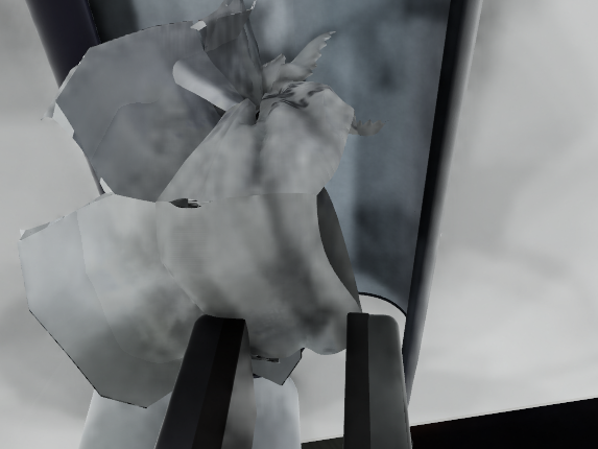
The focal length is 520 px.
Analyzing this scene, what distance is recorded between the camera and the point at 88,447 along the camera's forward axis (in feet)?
0.629

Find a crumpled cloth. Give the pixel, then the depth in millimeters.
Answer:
[169,171], 70 millimeters

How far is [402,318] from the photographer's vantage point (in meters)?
0.210

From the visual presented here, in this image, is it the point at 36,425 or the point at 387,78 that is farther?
the point at 36,425

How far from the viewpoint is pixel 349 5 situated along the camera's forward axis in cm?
12.6

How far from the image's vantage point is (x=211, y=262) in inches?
2.56

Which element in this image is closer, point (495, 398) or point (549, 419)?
point (495, 398)

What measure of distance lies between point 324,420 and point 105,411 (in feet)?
0.357

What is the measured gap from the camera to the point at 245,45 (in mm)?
96

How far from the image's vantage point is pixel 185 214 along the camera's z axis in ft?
0.208

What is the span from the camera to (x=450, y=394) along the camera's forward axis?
0.250 m

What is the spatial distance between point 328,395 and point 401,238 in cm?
11.1

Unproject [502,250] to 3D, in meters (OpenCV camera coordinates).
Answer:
(0.075, 0.009, 0.187)

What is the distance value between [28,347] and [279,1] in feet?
0.543

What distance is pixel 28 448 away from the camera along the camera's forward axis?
0.260m

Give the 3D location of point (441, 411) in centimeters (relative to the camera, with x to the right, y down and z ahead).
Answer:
(7.4, 9.6, 26.1)

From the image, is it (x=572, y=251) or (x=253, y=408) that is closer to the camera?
(x=253, y=408)
